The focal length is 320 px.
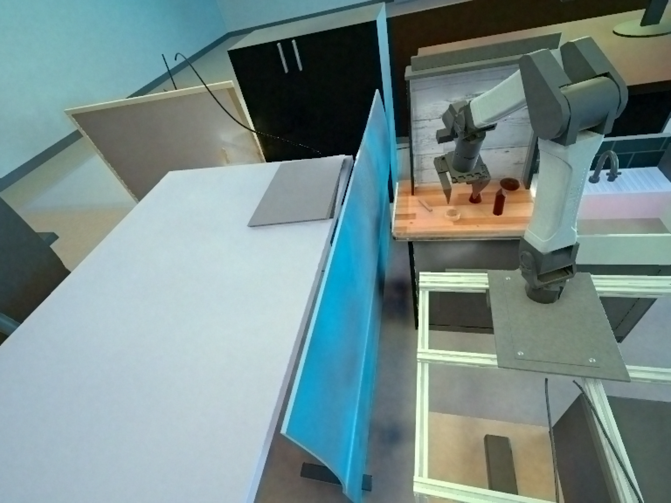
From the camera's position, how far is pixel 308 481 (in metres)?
1.02

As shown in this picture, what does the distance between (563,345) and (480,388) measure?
63.6cm

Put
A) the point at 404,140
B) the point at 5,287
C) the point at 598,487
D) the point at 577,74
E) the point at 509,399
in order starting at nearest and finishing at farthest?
1. the point at 577,74
2. the point at 598,487
3. the point at 5,287
4. the point at 509,399
5. the point at 404,140

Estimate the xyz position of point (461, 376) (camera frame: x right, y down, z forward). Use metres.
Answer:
(0.451, 0.448, 1.152)

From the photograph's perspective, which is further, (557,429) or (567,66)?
(557,429)

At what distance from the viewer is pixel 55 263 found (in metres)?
0.98

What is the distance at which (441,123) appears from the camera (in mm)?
924

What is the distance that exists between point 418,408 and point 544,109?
50.9cm

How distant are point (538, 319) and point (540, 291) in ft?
0.17

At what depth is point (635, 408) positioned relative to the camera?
24.73 inches

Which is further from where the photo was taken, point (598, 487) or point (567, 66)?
point (598, 487)

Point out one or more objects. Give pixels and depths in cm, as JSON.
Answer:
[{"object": "flat rectangular panel", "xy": [317, 176], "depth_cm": 92.8}]

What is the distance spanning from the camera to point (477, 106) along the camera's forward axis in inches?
24.47

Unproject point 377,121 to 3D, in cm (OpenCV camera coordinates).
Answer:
(15.9, -49.6, 123.1)

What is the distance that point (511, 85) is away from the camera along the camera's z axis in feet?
1.71

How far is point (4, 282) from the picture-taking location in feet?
2.80

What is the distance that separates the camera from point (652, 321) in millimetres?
1149

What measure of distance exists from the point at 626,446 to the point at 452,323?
2.143ft
